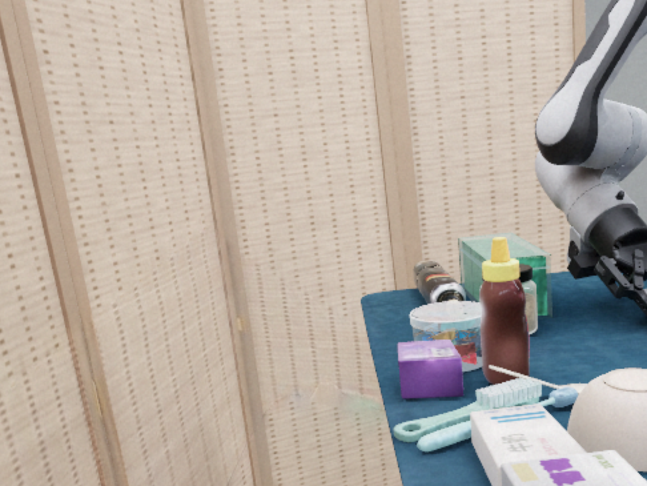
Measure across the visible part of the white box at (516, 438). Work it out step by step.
True size ≈ 7.4 cm
Edges: (480, 461), (552, 417)
Size in pixels = sqrt((552 - 480)^2 + (461 - 417)^2) = 84 px
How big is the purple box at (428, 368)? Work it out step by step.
True size ≈ 6.8 cm
Edges: (399, 370), (461, 367)
Size in pixels = sqrt((461 - 399)^2 + (370 - 367)^2) = 62 px
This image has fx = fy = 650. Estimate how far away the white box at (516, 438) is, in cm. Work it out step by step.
Depth = focal length * true size / size in pixels = 650 * 7.4 / 84 = 57.3 cm
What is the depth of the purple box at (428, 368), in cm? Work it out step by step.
Depth = focal length * true size / size in pixels = 650 * 6.8 / 62 = 71.3 cm
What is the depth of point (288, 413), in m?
1.576
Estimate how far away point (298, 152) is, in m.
1.464
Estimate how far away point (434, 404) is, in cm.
71.2
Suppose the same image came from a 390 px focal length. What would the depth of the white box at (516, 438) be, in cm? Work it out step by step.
Depth = focal length * true size / size in pixels = 390 * 7.4 / 84 = 34.4 cm
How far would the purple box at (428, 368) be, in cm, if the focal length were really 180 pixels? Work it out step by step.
Depth = focal length * true size / size in pixels = 180 * 6.8 / 62 = 19.7 cm
